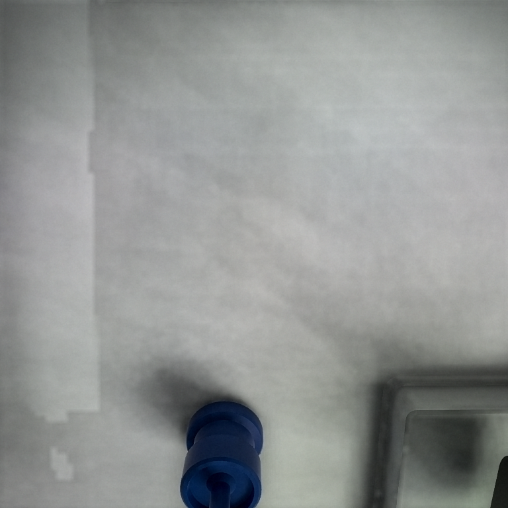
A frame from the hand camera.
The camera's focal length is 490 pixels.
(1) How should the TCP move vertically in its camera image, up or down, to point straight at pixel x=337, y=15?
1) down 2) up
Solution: 2
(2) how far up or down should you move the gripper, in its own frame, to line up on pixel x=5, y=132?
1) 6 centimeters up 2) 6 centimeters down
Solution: 1
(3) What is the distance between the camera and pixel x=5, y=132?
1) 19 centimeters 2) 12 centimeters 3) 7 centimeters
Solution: 3
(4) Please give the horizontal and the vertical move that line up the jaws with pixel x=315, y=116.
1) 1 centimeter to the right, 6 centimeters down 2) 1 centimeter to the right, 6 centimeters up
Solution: 2
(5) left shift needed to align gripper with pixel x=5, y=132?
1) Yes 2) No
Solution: 1
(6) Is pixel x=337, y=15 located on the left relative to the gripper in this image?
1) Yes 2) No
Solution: 2
